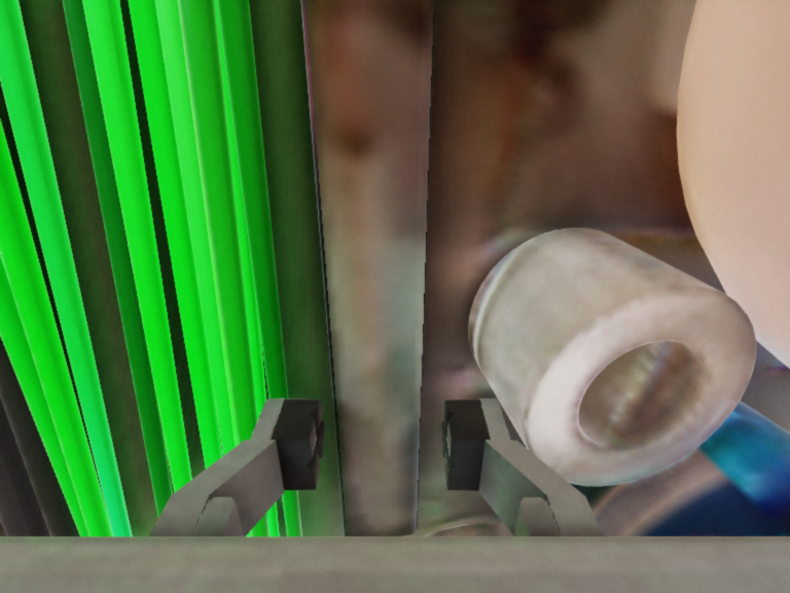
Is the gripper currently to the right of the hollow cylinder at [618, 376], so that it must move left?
No.
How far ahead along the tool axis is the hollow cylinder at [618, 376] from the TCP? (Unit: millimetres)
16 millimetres.
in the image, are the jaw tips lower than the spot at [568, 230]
Yes.
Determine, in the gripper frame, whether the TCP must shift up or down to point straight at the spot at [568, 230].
Up.
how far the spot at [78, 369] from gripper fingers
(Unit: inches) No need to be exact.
3 inches.
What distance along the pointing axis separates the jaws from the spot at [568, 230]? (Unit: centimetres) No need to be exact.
3 centimetres.
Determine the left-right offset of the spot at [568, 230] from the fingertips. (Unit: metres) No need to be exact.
Right 0.06 metres.
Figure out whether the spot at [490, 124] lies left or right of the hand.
Right.
